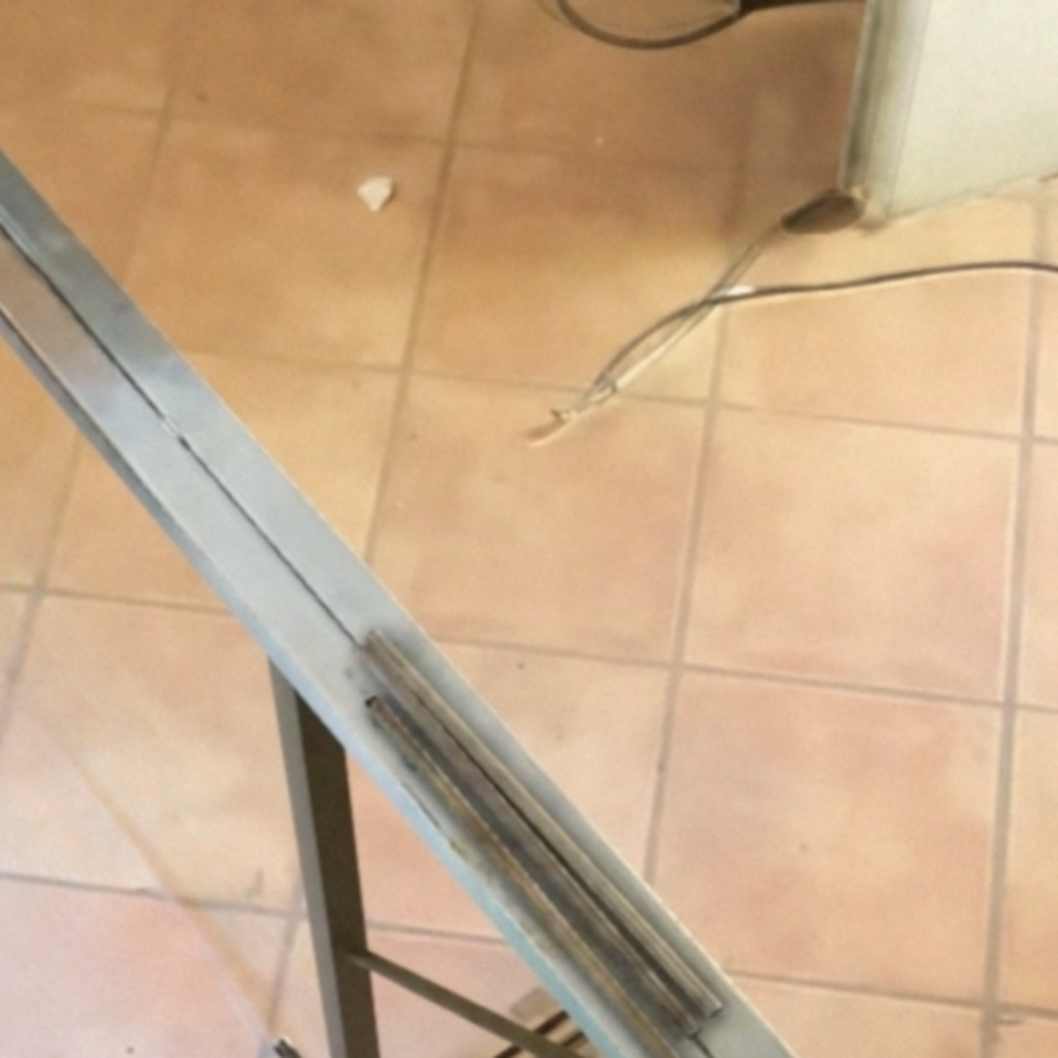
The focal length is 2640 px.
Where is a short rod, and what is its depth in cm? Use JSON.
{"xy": [536, 812], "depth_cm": 132.5}
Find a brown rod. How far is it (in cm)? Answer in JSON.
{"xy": [652, 982], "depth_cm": 128.0}
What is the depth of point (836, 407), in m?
2.61
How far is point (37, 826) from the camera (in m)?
2.40
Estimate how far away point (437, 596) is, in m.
2.51
